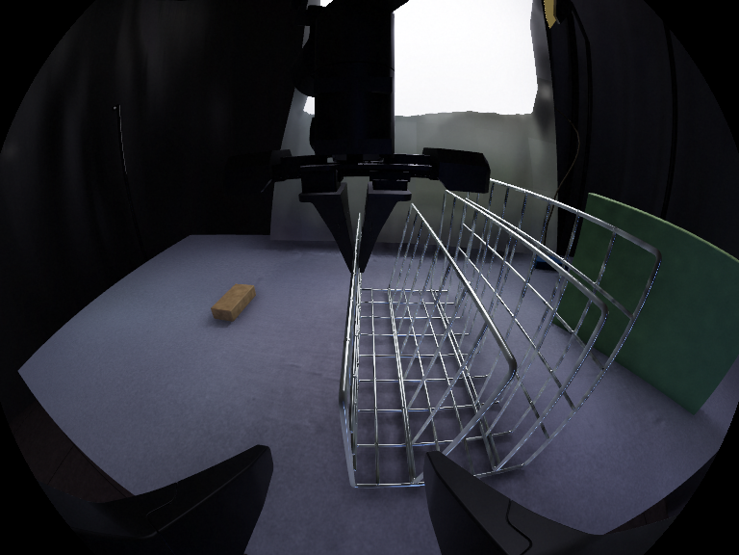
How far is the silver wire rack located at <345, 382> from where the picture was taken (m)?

0.085 metres

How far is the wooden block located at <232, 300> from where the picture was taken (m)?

0.286 metres

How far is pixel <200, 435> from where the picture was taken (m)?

0.147 metres

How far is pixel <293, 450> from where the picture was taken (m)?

0.150 metres

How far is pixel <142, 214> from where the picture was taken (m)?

1.256 metres

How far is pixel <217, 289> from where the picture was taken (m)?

0.337 metres

